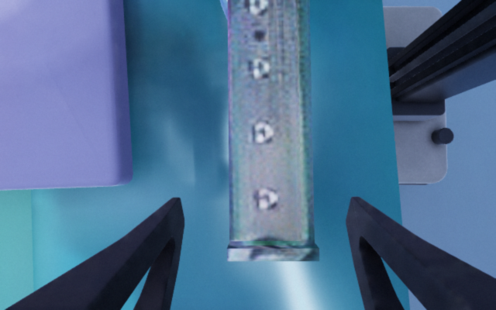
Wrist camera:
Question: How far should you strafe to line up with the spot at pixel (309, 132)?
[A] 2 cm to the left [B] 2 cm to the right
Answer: B

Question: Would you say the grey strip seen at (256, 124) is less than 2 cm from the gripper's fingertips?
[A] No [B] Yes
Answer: A

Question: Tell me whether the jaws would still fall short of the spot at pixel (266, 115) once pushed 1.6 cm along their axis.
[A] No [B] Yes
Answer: B

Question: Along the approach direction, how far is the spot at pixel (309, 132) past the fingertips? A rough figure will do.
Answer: 3 cm

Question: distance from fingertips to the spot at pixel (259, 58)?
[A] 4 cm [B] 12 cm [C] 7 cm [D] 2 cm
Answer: C

